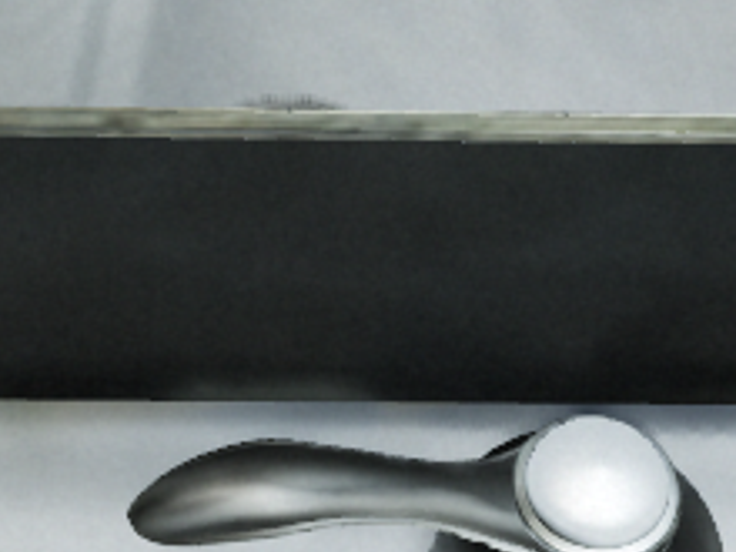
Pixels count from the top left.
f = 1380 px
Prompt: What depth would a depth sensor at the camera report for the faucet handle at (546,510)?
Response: Its depth is about 254 millimeters.

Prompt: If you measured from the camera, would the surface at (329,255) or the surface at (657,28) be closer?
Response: The surface at (657,28) is in front.

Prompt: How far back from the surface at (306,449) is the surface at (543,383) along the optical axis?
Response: The gap is 81 millimeters.

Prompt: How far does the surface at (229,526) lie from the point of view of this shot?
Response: The camera is 245 millimeters from the surface at (229,526).

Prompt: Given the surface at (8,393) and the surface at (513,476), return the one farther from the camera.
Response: The surface at (8,393) is further.

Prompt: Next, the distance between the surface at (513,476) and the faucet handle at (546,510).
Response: About 11 millimeters, straight-line.

